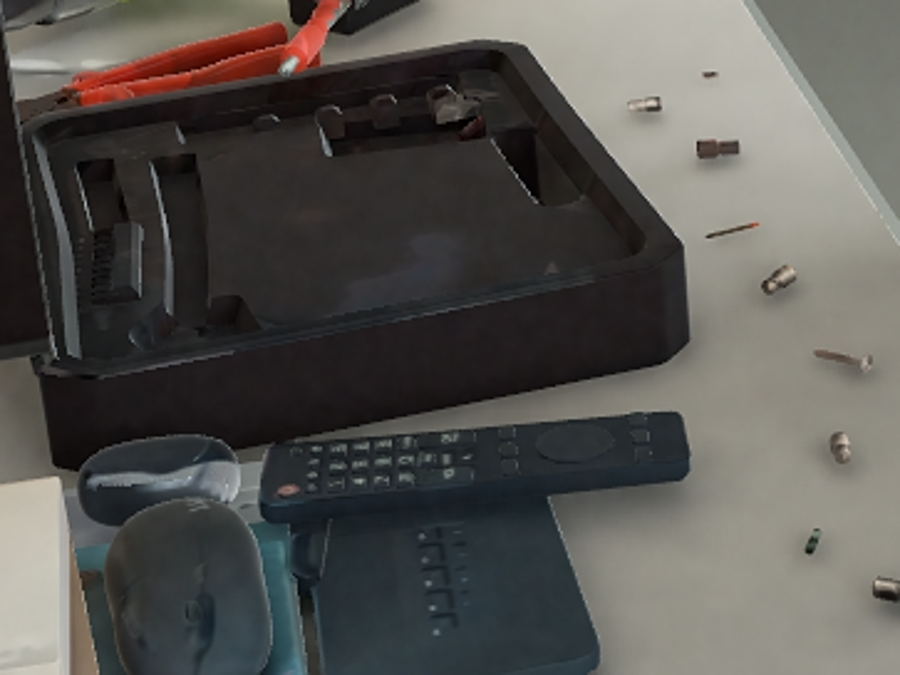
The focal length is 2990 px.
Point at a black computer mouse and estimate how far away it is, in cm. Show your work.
Pixel: (211, 596)
Edge pixels: (104, 586), (264, 586)
Apparent span = 264 - 104 = 160 px
Physical span ≈ 5.8 cm
Depth = focal length × physical span / apparent span = 2990 × 5.8 / 160 = 108.4 cm
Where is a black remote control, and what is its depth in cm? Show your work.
Pixel: (303, 495)
Edge pixels: (260, 486), (686, 441)
Apparent span = √((686 - 260)² + (486 - 441)²) = 428 px
Physical span ≈ 16.1 cm
Depth = focal length × physical span / apparent span = 2990 × 16.1 / 428 = 112.5 cm
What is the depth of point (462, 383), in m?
1.21
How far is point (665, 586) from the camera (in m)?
1.07
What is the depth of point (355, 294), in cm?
124.2
